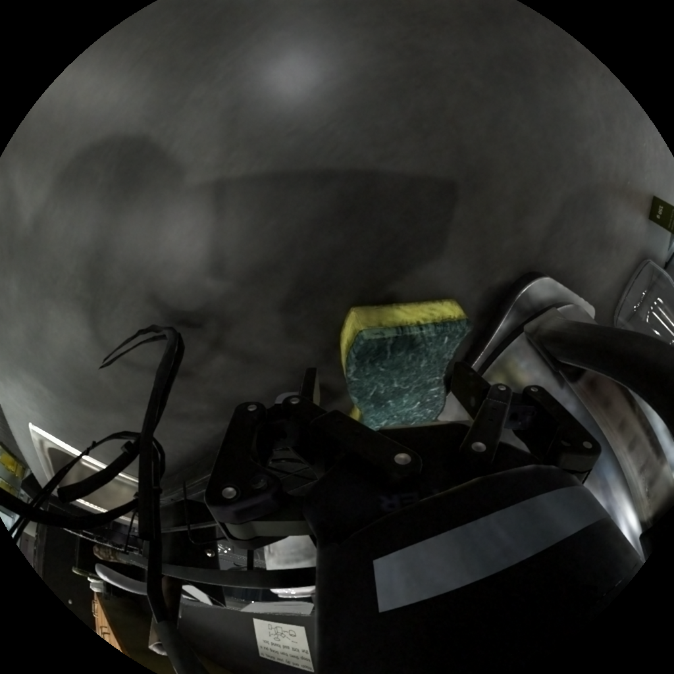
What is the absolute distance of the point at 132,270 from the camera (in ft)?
0.344

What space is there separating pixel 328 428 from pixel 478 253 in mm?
129

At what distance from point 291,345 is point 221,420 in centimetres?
10.1

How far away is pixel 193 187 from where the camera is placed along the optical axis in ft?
0.294

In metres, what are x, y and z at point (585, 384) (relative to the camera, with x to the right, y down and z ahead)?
(0.144, 0.027, 0.103)

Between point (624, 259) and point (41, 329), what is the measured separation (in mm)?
555

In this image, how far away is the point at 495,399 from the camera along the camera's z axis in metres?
0.103

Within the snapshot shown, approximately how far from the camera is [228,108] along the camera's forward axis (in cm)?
7.1

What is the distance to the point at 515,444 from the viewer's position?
141 millimetres

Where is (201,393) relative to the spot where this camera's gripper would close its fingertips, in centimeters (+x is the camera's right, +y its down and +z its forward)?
(-13.0, 1.9, 0.0)

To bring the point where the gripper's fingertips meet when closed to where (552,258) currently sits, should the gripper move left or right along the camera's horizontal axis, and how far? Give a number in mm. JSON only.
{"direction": "right", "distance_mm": 132}

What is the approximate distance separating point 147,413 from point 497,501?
12.2 cm

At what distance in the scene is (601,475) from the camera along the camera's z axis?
0.079 meters

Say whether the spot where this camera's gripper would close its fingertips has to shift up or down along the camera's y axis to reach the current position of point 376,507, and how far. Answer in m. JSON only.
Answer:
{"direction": "down", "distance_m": 0.024}

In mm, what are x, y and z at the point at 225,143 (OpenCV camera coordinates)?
(-46, -80, 81)

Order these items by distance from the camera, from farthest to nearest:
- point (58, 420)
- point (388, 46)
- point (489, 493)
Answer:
point (58, 420) > point (388, 46) > point (489, 493)

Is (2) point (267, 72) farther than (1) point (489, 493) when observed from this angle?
Yes

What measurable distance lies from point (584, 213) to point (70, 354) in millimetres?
405

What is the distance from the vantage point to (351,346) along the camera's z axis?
0.451 ft

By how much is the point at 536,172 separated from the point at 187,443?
13.82 inches

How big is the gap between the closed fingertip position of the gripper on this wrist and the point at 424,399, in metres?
0.036

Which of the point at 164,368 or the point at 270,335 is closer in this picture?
the point at 164,368

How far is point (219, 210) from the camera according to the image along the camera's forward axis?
0.326 feet

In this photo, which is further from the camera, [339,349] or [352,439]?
[339,349]

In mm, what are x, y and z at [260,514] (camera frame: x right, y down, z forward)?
(-22, 50, 61)

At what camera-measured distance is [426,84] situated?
7.3cm

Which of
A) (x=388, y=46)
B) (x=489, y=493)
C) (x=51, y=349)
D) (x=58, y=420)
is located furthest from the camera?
(x=58, y=420)
